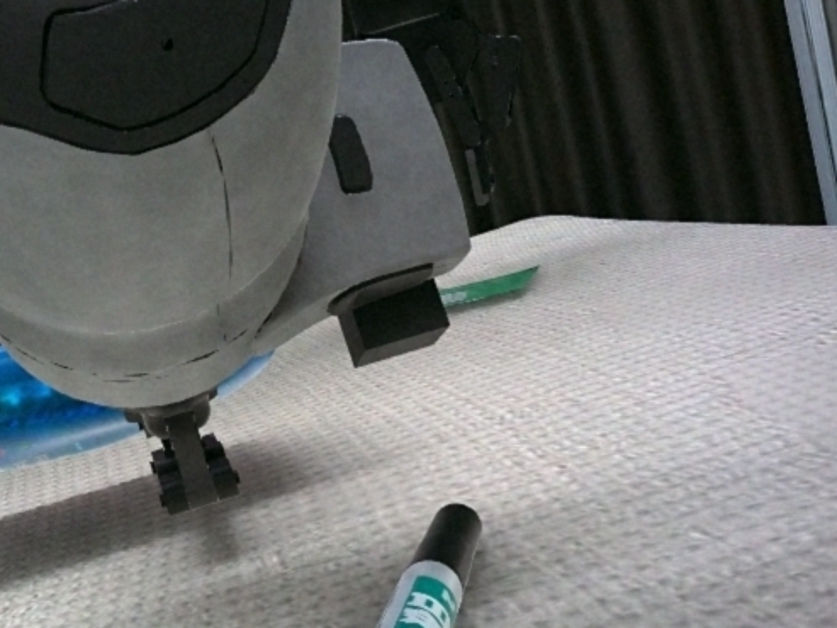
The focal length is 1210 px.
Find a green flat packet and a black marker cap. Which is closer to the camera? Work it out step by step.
Green flat packet: at (516, 279), depth ≈ 78.4 cm
Black marker cap: at (447, 532), depth ≈ 32.4 cm
Depths: 32.4 < 78.4
Answer: black marker cap
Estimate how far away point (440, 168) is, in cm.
31.9
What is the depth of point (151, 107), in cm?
16.7
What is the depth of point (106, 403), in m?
0.319
